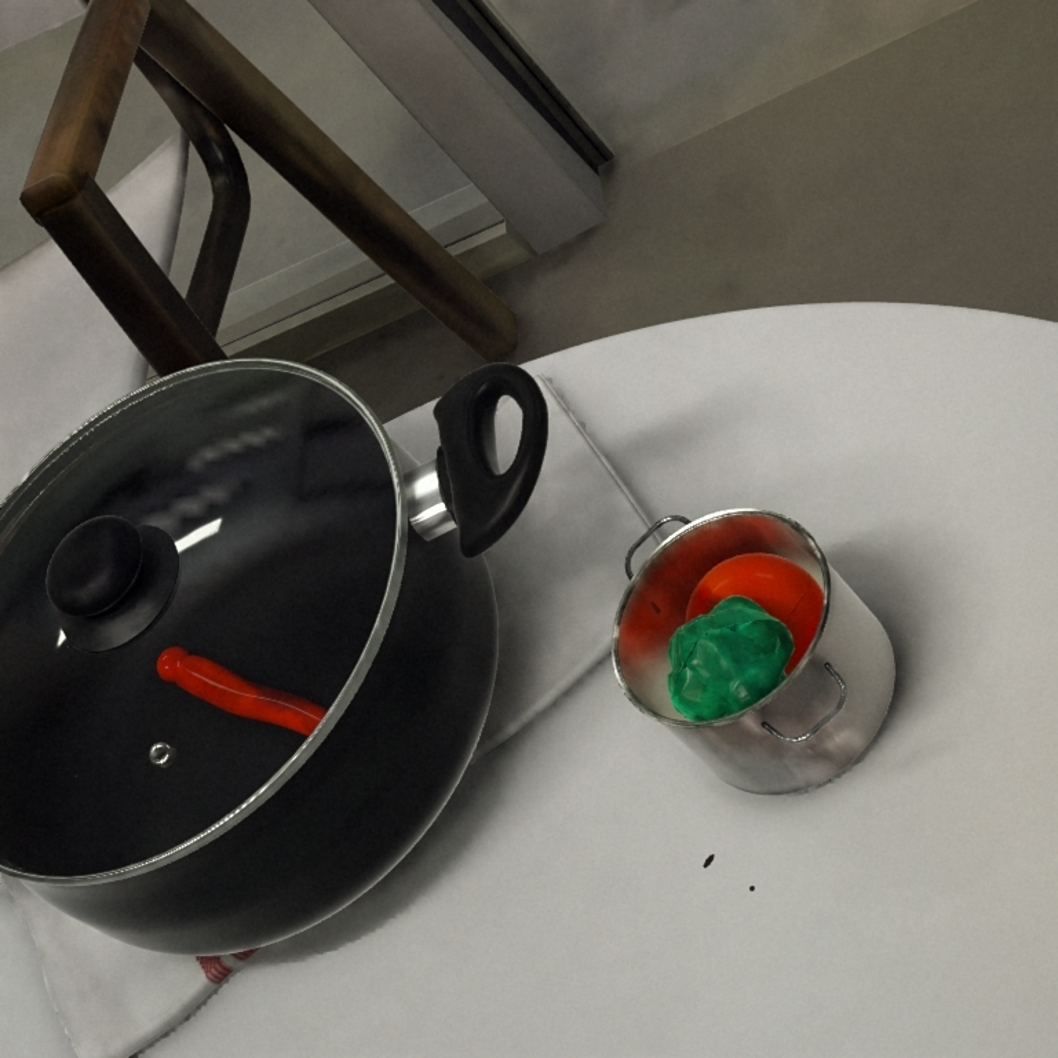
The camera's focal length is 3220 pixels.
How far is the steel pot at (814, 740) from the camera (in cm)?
121.3
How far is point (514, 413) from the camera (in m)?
1.429
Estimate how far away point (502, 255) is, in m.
2.543
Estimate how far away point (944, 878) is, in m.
1.197
